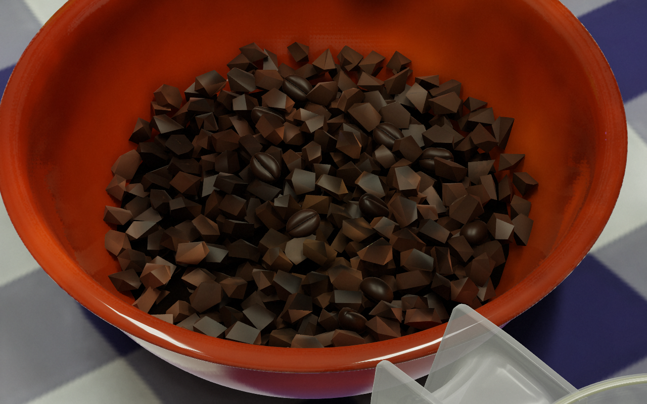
Estimate depth: the spot at (249, 98). (in centimeters) Number only. 45.8
Estimate the camera's range to the coffee bean @ (262, 168). (in centimeters) Number only. 44.1
Calculate the distance from the coffee bean @ (262, 168) to the spot at (605, 235). (in centimeters) Number only. 10.2
